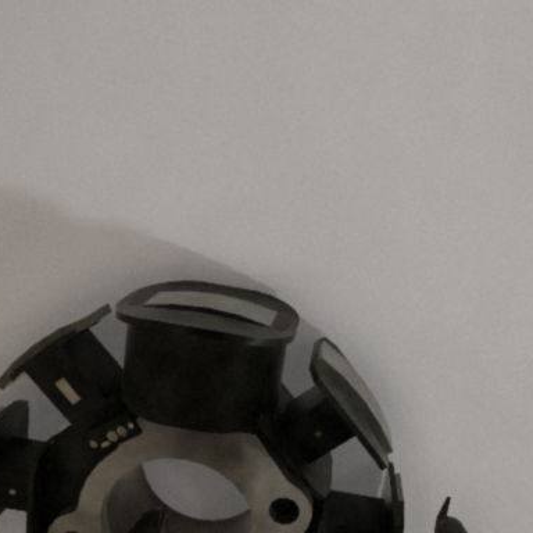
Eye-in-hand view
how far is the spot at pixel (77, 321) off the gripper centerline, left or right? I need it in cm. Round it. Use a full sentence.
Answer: To line the gripper up with the spot at pixel (77, 321), it needs to move 4 centimeters to the left.
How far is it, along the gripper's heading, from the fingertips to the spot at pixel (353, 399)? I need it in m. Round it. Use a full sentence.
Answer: The fingertips would draw level with the spot at pixel (353, 399) after a forward move of 0.01 meters.
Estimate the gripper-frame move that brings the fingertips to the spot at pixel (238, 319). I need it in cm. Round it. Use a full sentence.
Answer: The TCP reaches the spot at pixel (238, 319) after a tool-frame translation of 1 centimeter to the left, 4 centimeters up and 1 centimeter forward.
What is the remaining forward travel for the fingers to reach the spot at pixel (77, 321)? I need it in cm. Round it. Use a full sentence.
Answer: Depth-wise, along the approach, the spot at pixel (77, 321) lies in front of the fingers by 1 centimeter.
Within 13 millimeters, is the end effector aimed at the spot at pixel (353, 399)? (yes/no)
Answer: No
